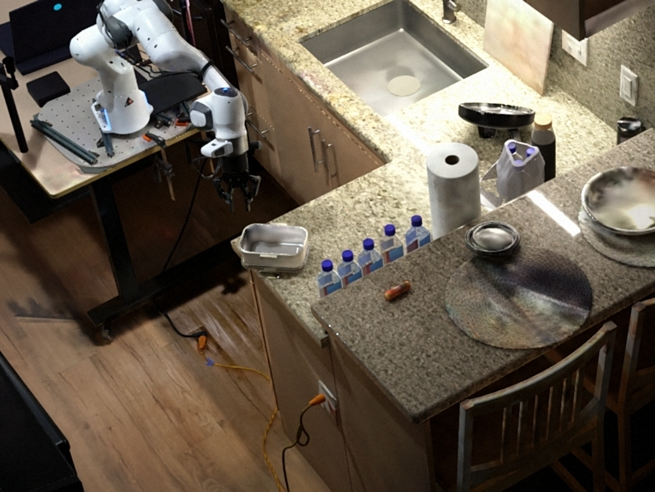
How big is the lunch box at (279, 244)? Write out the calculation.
Real size: about 19.6 cm
Opposite edges: (239, 242), (307, 246)
Apparent size = sqrt((307 - 239)^2 + (246 - 242)^2) = 68 px
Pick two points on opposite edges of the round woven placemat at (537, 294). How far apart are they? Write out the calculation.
Real size: about 38.4 cm
Opposite edges: (448, 314), (589, 283)
Apparent size = sqrt((589 - 448)^2 + (314 - 283)^2) = 144 px
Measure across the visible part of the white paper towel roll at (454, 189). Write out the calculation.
Real size: about 14.1 cm
Opposite edges: (428, 192), (479, 188)
Apparent size = sqrt((479 - 428)^2 + (192 - 188)^2) = 51 px
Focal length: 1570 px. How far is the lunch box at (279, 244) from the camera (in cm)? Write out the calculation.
Distance = focal length * real size / apparent size = 1570 * 19.6 / 68 = 452.5 cm
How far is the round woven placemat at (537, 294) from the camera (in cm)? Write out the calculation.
Distance = focal length * real size / apparent size = 1570 * 38.4 / 144 = 418.7 cm
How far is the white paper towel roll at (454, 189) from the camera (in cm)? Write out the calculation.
Distance = focal length * real size / apparent size = 1570 * 14.1 / 51 = 434.1 cm
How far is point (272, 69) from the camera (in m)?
5.38
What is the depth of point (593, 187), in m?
4.37
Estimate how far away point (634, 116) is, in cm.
462.4
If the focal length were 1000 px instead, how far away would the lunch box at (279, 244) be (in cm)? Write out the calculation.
Distance = focal length * real size / apparent size = 1000 * 19.6 / 68 = 288.2 cm
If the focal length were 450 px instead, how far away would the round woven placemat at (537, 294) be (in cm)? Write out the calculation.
Distance = focal length * real size / apparent size = 450 * 38.4 / 144 = 120.0 cm
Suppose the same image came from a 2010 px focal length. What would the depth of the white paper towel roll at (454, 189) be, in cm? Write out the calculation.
Distance = focal length * real size / apparent size = 2010 * 14.1 / 51 = 555.7 cm
